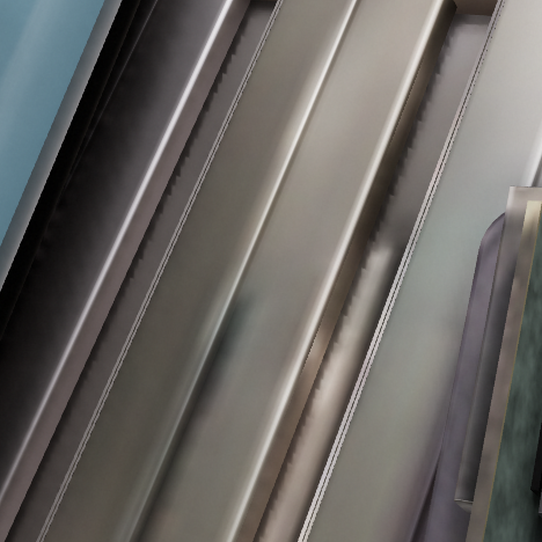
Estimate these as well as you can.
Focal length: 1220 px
> Compute the depth of the spot at pixel (149, 536) in camera coordinates. A rough figure will do.
17cm
> Next, the distance between the spot at pixel (427, 414) and the spot at pixel (431, 145). A rough figure will do.
5cm
> Tell me how far into the scene the spot at pixel (427, 414) sits, measured from the camera. A rough figure will do.
16cm
> In this photo, does the spot at pixel (51, 512) lie less than 31cm from the point the shot was taken from? Reply YES or NO.
YES
> What's the z-distance of the spot at pixel (380, 408) from the camera? A rough figure will do.
16cm
> How far is it from the spot at pixel (461, 423) over to the spot at pixel (149, 536)? A rough figure will do.
5cm
